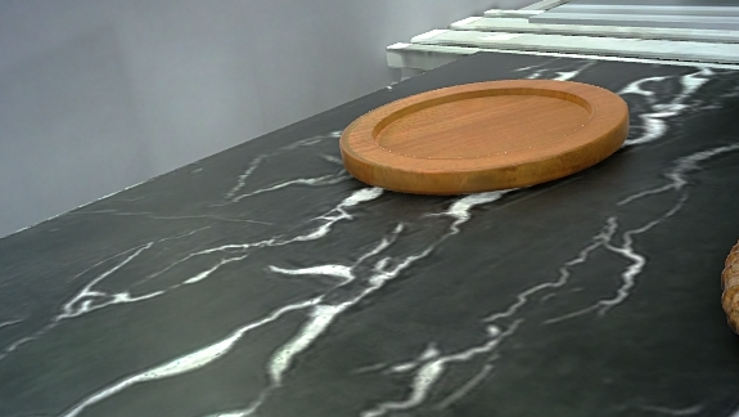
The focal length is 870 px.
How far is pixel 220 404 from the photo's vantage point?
0.162 metres

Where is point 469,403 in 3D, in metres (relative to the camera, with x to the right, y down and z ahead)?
(0.017, 0.034, 0.151)

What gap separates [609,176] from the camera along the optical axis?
23.6 cm

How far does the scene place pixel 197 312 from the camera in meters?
0.199

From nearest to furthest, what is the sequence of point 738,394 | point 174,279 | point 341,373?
point 738,394, point 341,373, point 174,279

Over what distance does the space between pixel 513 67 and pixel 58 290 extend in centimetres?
21.2

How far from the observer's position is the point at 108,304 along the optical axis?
8.25 inches

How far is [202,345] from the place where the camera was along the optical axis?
0.184 m

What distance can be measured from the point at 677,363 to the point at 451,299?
0.050m

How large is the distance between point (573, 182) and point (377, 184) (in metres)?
0.055

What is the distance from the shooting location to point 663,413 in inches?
5.53

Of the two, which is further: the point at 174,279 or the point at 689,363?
the point at 174,279

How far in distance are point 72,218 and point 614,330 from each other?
176 millimetres

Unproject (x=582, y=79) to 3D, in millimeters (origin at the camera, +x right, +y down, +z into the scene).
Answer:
(81, -49, 328)

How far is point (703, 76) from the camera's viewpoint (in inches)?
12.12

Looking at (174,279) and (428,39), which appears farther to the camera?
(428,39)

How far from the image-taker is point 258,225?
241mm
